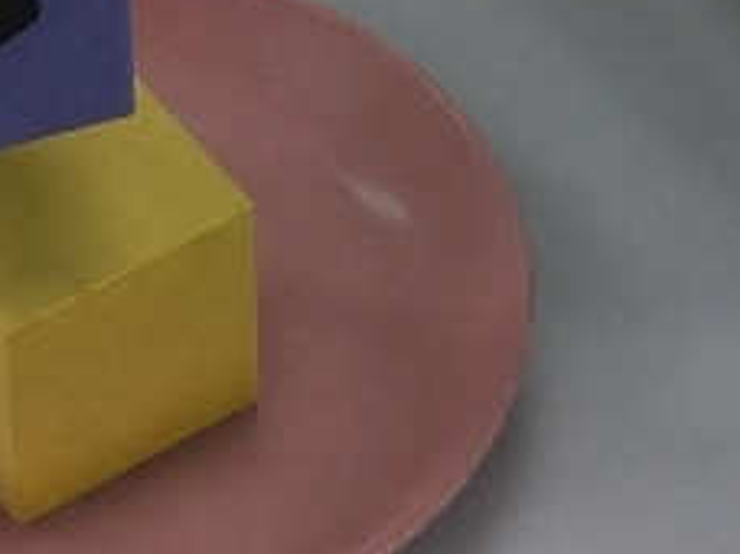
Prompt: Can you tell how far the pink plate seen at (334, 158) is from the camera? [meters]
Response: approximately 1.50 meters

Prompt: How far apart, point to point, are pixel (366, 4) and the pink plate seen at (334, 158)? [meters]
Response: approximately 0.05 meters

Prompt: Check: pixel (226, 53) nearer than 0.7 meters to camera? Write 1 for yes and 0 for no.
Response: 0

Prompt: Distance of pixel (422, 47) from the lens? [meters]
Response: approximately 1.53 meters

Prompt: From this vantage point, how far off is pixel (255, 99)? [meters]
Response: approximately 1.51 meters

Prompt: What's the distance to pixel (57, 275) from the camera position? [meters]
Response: approximately 1.40 meters

